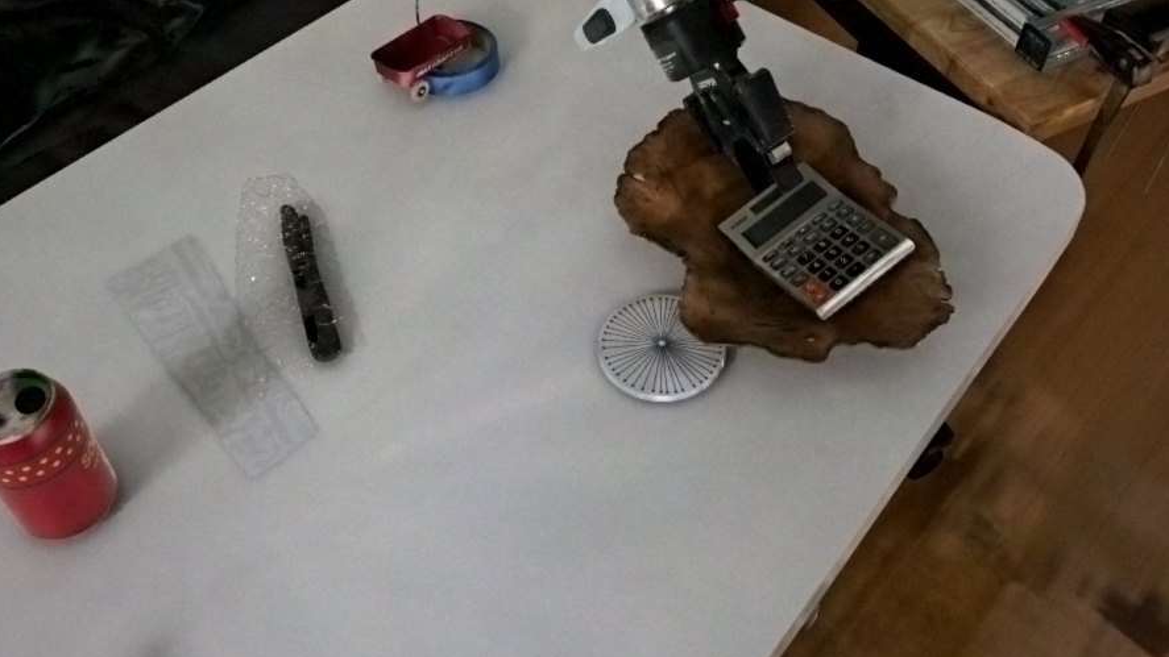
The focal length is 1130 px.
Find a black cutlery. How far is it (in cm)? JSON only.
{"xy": [276, 306], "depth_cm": 90.2}
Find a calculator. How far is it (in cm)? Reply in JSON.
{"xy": [778, 228], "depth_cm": 95.7}
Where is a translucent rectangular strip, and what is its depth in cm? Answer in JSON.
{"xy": [195, 337], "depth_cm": 89.7}
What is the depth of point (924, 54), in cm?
120.3
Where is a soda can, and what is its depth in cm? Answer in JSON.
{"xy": [48, 498], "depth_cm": 73.5}
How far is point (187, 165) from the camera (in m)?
1.036
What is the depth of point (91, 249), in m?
0.961
